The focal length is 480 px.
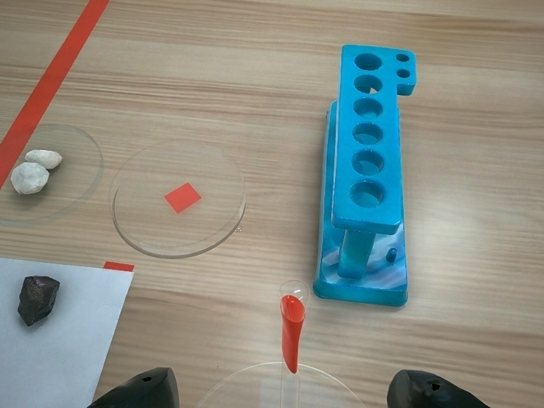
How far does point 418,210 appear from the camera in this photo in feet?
1.112

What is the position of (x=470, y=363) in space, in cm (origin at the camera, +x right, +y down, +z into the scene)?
(11.6, 9.3, 27.6)

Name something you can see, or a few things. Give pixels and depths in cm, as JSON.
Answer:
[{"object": "dark brown stone", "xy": [34, 288], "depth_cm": 28.1}, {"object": "clear tube", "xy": [297, 301], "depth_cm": 14.9}, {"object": "blue test tube rack", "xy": [363, 183], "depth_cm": 26.0}, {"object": "empty clear petri dish", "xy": [160, 211], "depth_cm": 33.4}]

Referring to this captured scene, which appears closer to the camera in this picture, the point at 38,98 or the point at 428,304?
the point at 428,304

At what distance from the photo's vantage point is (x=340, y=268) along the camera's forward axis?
0.284 m

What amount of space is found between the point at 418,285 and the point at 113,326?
0.192 meters

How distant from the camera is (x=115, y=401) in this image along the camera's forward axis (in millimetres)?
90

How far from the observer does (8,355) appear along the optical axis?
0.277 meters

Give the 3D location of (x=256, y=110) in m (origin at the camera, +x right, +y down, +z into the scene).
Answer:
(-0.013, -0.078, 0.397)

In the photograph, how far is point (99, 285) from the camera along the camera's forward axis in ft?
0.989

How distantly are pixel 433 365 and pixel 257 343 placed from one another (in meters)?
0.103

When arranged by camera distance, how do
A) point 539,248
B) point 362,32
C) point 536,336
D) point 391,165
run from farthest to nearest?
point 362,32
point 539,248
point 536,336
point 391,165

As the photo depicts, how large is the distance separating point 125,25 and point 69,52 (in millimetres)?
62

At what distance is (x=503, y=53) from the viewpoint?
1.451ft

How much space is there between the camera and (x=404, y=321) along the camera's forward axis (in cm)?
29.1

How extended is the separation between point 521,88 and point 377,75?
182 mm

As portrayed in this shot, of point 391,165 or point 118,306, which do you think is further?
point 118,306

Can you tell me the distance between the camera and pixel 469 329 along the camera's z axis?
0.288m
